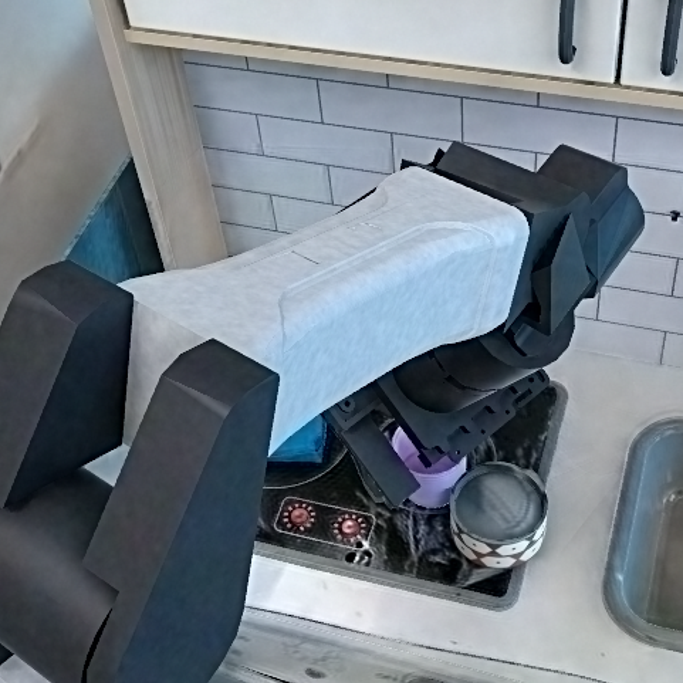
Does the gap between the lens and the surface at (175, 249) exceed 43 cm? Write 1 for yes and 0 for no.
1
How far is the surface at (209, 46) from where the picture was taken? Reply in plain English.
It's 73.5 cm away.
Can you see whether the surface at (185, 391) or the patterned bowl at (482, 550) is farther from the camera? Reply in plain English.
Farther: the patterned bowl at (482, 550)
The surface at (619, 107) — depth? Reply in plain English.
That's 75.1 cm.
